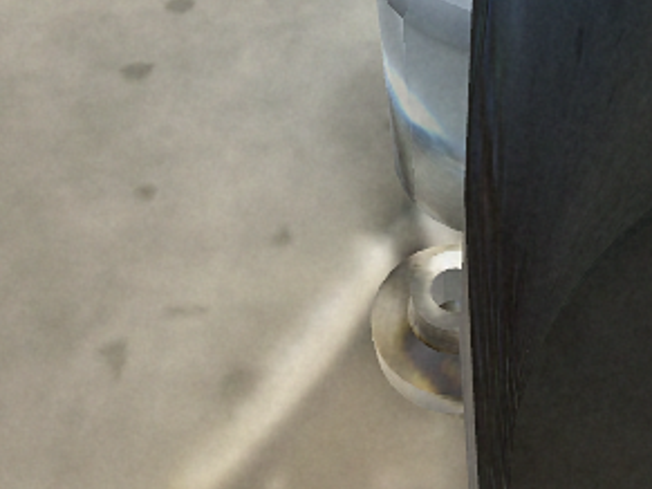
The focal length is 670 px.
Q1. Please tell me whether the spot at pixel x=628, y=81 or the spot at pixel x=597, y=366 is farther from the camera.
A1. the spot at pixel x=597, y=366

Q2. Please tell me whether the spot at pixel x=572, y=52 or the spot at pixel x=433, y=70 is farther from the camera.
A2. the spot at pixel x=433, y=70

Q3. Please tell me whether the spot at pixel x=644, y=45 or the spot at pixel x=590, y=429 is farther from the camera.
A3. the spot at pixel x=590, y=429

Q4. What's the 3D distance the spot at pixel x=590, y=429 to the spot at pixel x=406, y=14? Measure in centimeters.
A4. 9 cm

Q5. How far apart, point to point, are the spot at pixel x=628, y=81 and the spot at pixel x=433, y=70? Measure in centimeters.
A5. 4 cm

Q6. what is distance of the spot at pixel x=406, y=14 to the camera
Measure in centimeters.
A6. 12 cm

